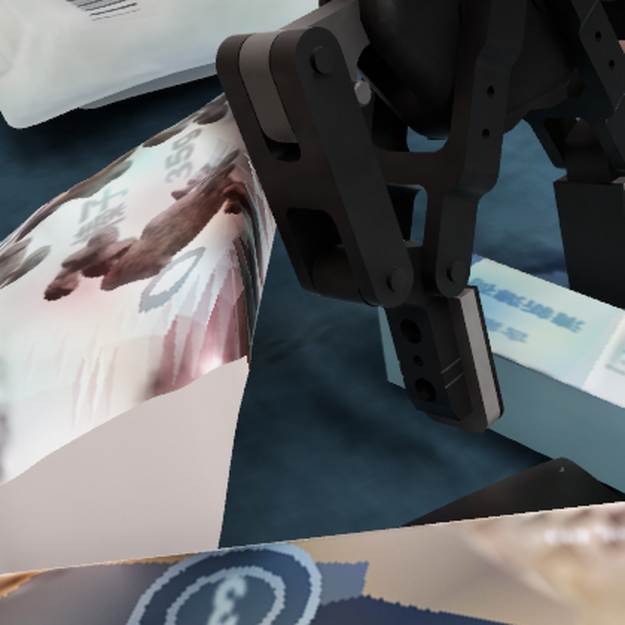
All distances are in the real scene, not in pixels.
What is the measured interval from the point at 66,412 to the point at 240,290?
0.140 feet

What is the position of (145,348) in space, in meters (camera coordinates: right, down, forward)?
(-0.034, 0.007, 0.208)

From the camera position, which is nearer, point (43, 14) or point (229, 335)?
point (229, 335)

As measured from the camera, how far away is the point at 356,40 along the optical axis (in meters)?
0.205

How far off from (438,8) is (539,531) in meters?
0.109

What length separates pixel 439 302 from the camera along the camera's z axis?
22.8 centimetres

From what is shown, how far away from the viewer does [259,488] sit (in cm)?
26.2

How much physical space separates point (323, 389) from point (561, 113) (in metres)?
0.102

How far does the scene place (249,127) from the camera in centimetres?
20.6

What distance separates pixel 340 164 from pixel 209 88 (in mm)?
326

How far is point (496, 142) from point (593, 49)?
0.138 ft

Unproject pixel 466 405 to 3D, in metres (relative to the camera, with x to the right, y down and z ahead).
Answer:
(0.037, 0.022, 0.240)

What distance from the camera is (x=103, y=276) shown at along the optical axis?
225 millimetres

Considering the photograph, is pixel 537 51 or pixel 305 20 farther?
pixel 537 51

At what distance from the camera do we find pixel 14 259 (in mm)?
244

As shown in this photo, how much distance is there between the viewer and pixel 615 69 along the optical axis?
24.6 centimetres

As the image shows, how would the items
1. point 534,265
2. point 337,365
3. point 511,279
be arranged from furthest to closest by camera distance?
point 534,265
point 337,365
point 511,279

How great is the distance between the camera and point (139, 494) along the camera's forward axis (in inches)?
8.56

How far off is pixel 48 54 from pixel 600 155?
0.283 m

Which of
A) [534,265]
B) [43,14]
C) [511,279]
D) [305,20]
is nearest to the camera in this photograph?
[305,20]

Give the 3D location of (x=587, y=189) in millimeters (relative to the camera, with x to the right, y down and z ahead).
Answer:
(76, -34, 274)

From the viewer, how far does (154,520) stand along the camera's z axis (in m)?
0.222

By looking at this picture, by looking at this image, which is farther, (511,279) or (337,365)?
(337,365)
